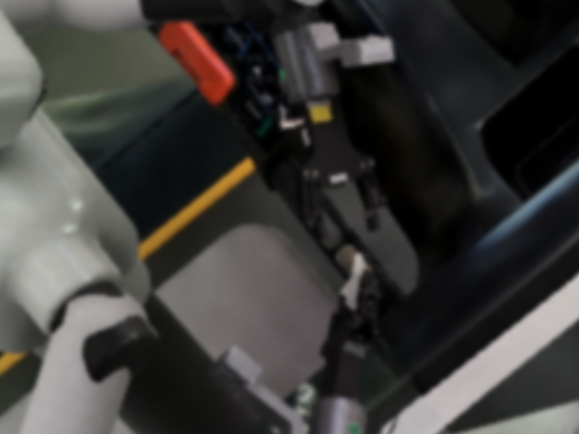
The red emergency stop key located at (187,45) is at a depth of 4.7 m.
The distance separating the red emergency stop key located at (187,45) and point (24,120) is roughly 0.5 m.
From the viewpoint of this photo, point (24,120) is 4.2 m away.
